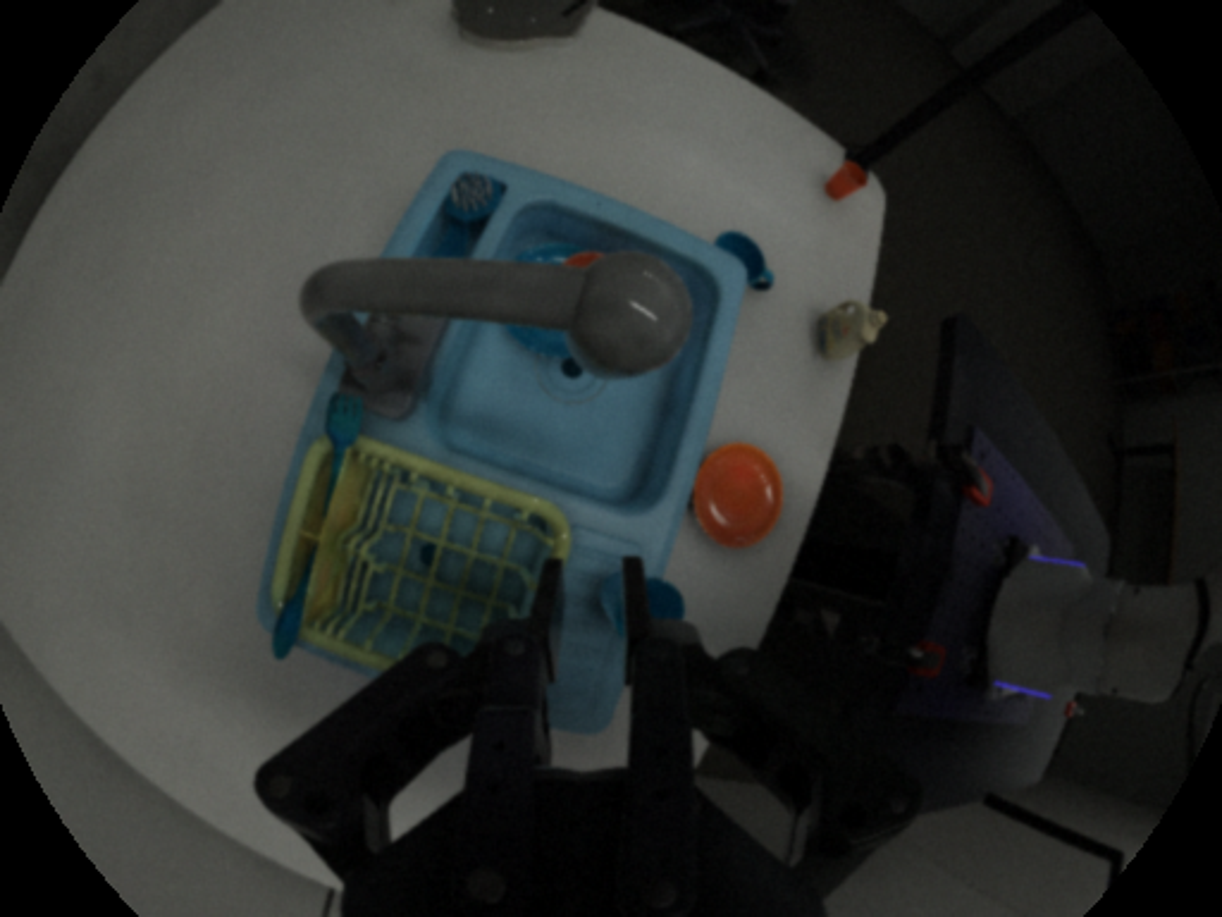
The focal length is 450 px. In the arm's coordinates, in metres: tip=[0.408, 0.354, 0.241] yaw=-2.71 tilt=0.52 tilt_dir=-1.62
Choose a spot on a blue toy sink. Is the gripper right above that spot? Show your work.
Blue toy sink: pixel (380, 309)
Going straight down, the gripper lands at: (537, 527)
Error right in the image ~ -0.068 m
Error up in the image ~ 0.082 m
Image right, in the arm's axes = (cos(yaw), sin(yaw)) = (cos(-2.71), sin(-2.71)) = (-0.908, -0.418)
Image up, in the arm's axes = (-sin(yaw), cos(yaw)) = (0.418, -0.908)
Move = error right * image right + error up * image up = -0.068 * (-0.908, -0.418) + 0.082 * (0.418, -0.908) = (0.096, -0.046) m
New position = tip + move = (0.408, 0.354) + (0.096, -0.046) = (0.504, 0.308) m
Distance to move = sqrt(0.096**2 + (-0.046)**2) = 0.106 m
Lined up (within 0.02 m)? 0.106 >= 0.02, so no
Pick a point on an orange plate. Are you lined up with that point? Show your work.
Orange plate: pixel (729, 476)
Going straight down, the gripper lands at: (537, 527)
Error right in the image ~ 0.184 m
Error up in the image ~ 0.039 m
Image right, in the arm's axes = (cos(yaw), sin(yaw)) = (cos(-2.71), sin(-2.71)) = (-0.908, -0.418)
Image up, in the arm's axes = (-sin(yaw), cos(yaw)) = (0.418, -0.908)
Move = error right * image right + error up * image up = 0.184 * (-0.908, -0.418) + 0.039 * (0.418, -0.908) = (-0.151, -0.112) m
New position = tip + move = (0.408, 0.354) + (-0.151, -0.112) = (0.257, 0.242) m
Distance to move = sqrt((-0.151)**2 + (-0.112)**2) = 0.188 m
Lined up (within 0.02 m)? 0.188 >= 0.02, so no
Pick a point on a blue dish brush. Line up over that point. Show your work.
Blue dish brush: pixel (468, 208)
Going straight down, the gripper lands at: (537, 527)
Error right in the image ~ -0.061 m
Error up in the image ~ 0.228 m
Image right, in the arm's axes = (cos(yaw), sin(yaw)) = (cos(-2.71), sin(-2.71)) = (-0.908, -0.418)
Image up, in the arm's axes = (-sin(yaw), cos(yaw)) = (0.418, -0.908)
Move = error right * image right + error up * image up = -0.061 * (-0.908, -0.418) + 0.228 * (0.418, -0.908) = (0.151, -0.182) m
New position = tip + move = (0.408, 0.354) + (0.151, -0.182) = (0.559, 0.172) m
Distance to move = sqrt(0.151**2 + (-0.182)**2) = 0.236 m
Lined up already (within 0.02 m)? 0.236 >= 0.02, so no
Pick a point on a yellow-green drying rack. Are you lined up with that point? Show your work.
Yellow-green drying rack: pixel (335, 559)
Going straight down, the gripper lands at: (537, 527)
Error right in the image ~ -0.146 m
Error up in the image ~ -0.021 m
Image right, in the arm's axes = (cos(yaw), sin(yaw)) = (cos(-2.71), sin(-2.71)) = (-0.908, -0.418)
Image up, in the arm's axes = (-sin(yaw), cos(yaw)) = (0.418, -0.908)
Move = error right * image right + error up * image up = -0.146 * (-0.908, -0.418) + (-0.021) * (0.418, -0.908) = (0.124, 0.080) m
New position = tip + move = (0.408, 0.354) + (0.124, 0.080) = (0.532, 0.434) m
Distance to move = sqrt(0.124**2 + 0.080**2) = 0.148 m
Lined up (within 0.02 m)? 0.148 >= 0.02, so no
